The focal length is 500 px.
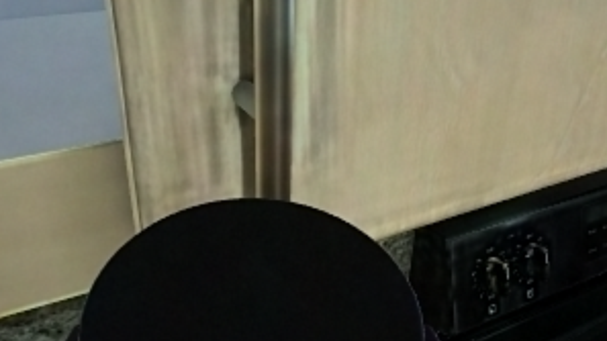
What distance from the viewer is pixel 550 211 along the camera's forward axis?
2.477 feet

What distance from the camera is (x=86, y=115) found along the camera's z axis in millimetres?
203

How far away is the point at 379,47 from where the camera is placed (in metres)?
0.20

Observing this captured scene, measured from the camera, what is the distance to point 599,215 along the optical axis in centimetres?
80.9

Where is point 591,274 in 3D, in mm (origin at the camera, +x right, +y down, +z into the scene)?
(431, 150, 827)

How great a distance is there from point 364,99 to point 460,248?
1.725ft

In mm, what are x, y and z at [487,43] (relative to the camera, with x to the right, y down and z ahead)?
(81, -59, 227)

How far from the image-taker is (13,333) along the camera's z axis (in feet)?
1.67

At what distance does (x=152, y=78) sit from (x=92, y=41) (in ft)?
0.61

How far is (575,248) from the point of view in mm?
797

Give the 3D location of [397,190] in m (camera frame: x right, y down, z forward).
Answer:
(0.042, 0.008, 0.241)

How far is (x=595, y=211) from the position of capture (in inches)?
31.60

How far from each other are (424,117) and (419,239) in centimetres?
51.8

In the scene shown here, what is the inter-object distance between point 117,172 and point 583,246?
790 mm

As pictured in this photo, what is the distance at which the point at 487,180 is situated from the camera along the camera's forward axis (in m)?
0.27

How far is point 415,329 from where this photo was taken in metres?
0.10
